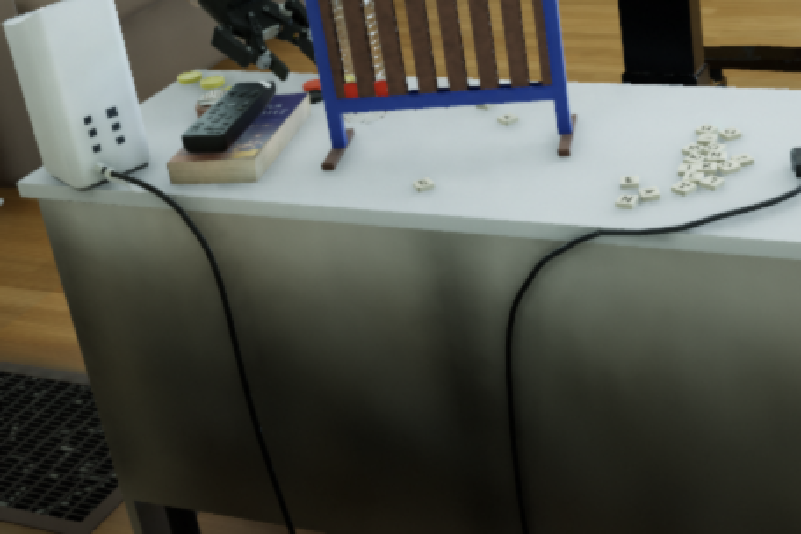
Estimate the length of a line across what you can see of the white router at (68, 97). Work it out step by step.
Actual size ≈ 12.1 cm
Edge pixels: (28, 109), (131, 79)
Apparent size = √((131 - 28)² + (109 - 79)²) = 107 px
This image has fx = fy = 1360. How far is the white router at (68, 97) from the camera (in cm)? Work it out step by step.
Depth = focal length · actual size / apparent size = 1360 · 12.1 / 107 = 153.8 cm
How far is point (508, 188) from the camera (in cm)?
141.8
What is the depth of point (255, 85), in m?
1.63
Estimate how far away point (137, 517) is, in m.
1.75
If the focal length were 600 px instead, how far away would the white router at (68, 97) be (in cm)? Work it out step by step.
Depth = focal length · actual size / apparent size = 600 · 12.1 / 107 = 67.9 cm
